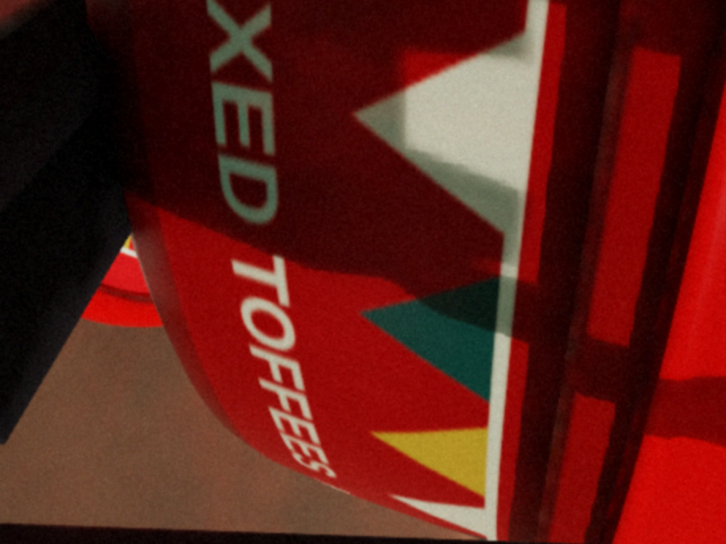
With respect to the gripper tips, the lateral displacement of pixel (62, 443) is 5.2 in to the left.
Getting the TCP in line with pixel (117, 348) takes 4.7 in to the left and 6.9 in down.
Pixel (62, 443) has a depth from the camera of 11.5 in.
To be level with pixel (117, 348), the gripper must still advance 5.5 in.
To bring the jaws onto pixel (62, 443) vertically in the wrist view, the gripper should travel 7.6 in down.
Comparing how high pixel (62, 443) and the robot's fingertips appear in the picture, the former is lower.
